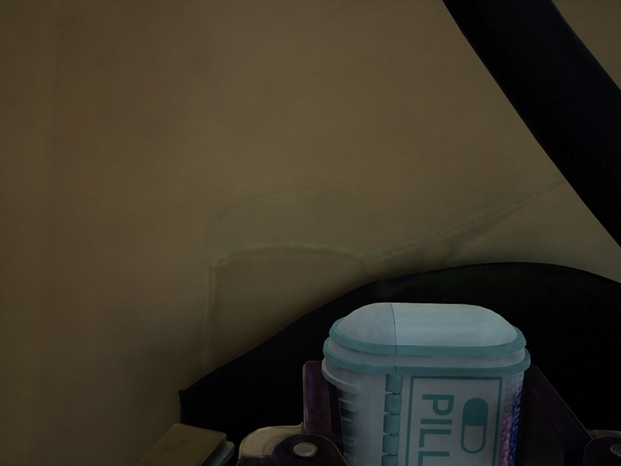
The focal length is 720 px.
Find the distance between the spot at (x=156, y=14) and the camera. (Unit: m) roughly 0.262 meters
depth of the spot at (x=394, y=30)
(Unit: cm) roughly 26.5 centimeters
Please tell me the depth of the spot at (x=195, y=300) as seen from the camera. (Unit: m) roughly 0.284 meters
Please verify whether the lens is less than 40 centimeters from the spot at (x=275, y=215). yes
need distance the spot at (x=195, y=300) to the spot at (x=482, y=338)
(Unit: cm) roughly 15.8 centimeters
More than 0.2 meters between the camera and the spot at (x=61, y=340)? yes
